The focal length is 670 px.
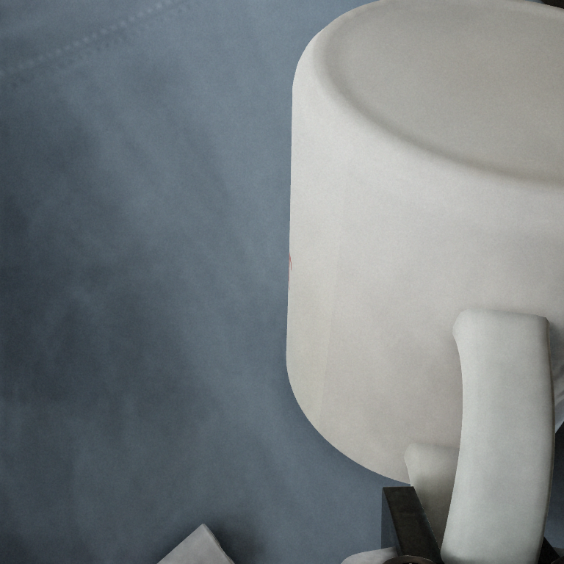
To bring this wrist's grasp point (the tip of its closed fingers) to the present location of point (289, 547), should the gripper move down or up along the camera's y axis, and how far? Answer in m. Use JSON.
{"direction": "down", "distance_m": 0.024}

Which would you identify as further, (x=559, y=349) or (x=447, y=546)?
(x=559, y=349)

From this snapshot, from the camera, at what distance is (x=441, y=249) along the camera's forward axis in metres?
0.126

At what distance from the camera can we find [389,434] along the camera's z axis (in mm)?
174

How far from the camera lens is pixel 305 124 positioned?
0.461ft

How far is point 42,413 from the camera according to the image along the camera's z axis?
0.758 feet

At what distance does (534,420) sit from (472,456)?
0.043 feet

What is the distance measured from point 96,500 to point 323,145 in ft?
0.476

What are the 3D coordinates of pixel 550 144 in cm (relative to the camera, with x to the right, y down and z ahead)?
(5.1, -2.6, 12.9)

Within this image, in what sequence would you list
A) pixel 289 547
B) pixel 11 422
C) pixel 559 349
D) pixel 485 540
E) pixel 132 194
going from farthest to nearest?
pixel 132 194 → pixel 11 422 → pixel 289 547 → pixel 559 349 → pixel 485 540

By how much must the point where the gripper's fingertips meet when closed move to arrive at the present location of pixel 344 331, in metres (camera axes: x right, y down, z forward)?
(-0.023, -0.047, 0.000)

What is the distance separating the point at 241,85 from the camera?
0.286 m

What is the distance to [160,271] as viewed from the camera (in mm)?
255

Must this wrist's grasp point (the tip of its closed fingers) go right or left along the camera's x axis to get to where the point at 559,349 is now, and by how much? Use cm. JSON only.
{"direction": "right", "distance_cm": 2.1}

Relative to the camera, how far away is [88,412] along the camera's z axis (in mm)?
231

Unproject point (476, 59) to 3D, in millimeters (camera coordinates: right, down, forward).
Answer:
(44, -51, 153)

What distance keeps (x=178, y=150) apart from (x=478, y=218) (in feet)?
0.587

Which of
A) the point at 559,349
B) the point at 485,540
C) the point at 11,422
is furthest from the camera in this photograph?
the point at 11,422

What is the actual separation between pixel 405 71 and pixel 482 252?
0.048m

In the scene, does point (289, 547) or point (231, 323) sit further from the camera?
point (231, 323)

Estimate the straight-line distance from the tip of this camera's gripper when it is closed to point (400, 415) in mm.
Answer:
28

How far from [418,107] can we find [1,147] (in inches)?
7.99

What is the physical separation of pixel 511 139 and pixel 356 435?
91 millimetres

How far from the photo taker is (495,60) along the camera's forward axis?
154 millimetres

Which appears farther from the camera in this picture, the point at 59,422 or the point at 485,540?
the point at 59,422

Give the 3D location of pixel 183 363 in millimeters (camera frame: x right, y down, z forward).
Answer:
(-35, 29, 239)

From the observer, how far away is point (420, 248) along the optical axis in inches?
5.07
